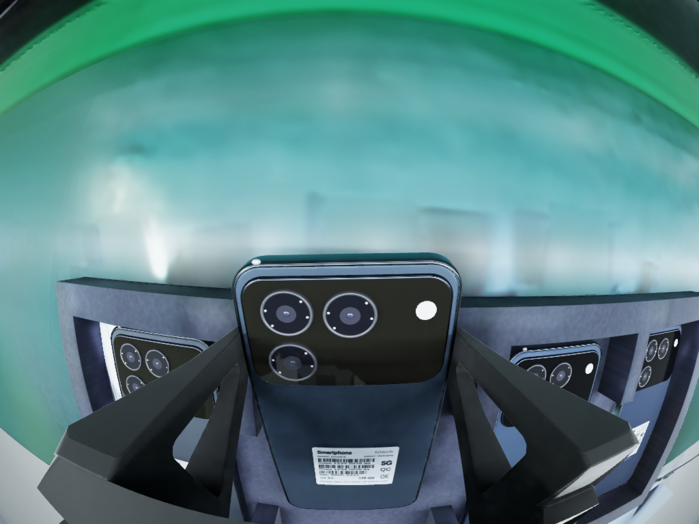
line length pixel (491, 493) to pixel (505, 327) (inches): 2.9
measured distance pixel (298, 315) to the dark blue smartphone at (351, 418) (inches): 2.1
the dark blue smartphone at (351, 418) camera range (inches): 4.5
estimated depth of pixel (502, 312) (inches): 4.7
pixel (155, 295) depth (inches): 4.8
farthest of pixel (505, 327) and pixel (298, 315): pixel (505, 327)
